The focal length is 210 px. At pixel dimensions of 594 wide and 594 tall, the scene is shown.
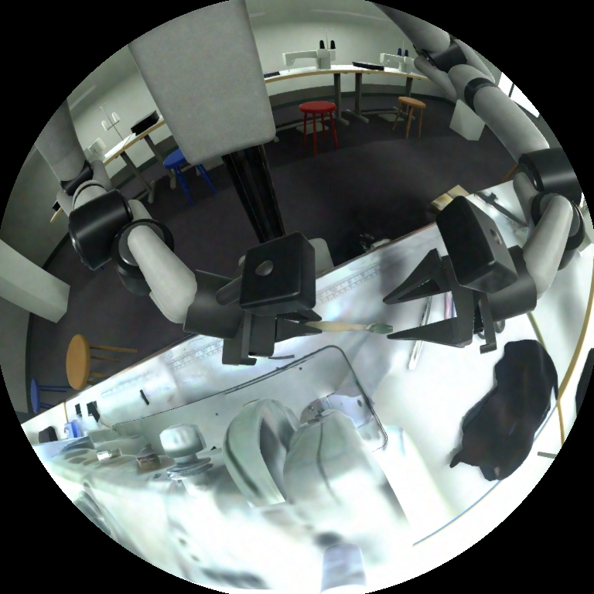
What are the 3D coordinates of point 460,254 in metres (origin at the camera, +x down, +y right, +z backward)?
(-0.019, 0.073, -0.073)

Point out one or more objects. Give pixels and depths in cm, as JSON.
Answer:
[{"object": "dark garment", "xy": [509, 400], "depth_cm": 18.2}]

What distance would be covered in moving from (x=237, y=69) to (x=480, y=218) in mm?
333

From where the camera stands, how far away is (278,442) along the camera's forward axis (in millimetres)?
71

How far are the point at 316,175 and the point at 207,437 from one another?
69.94 inches

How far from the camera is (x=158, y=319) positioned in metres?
1.20

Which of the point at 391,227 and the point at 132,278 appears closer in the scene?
the point at 132,278

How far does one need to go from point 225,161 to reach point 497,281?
525mm

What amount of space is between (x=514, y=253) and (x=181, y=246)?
1720 mm

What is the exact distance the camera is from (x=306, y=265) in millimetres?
112

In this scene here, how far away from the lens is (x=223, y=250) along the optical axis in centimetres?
133.0

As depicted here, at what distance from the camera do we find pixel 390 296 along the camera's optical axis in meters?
0.19

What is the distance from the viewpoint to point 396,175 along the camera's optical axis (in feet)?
4.72

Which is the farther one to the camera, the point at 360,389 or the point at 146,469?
the point at 360,389

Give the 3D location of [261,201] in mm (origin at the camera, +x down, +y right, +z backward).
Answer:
(-278, -102, -563)

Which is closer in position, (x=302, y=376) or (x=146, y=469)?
(x=146, y=469)

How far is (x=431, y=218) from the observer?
4.075ft

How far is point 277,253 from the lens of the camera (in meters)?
0.12
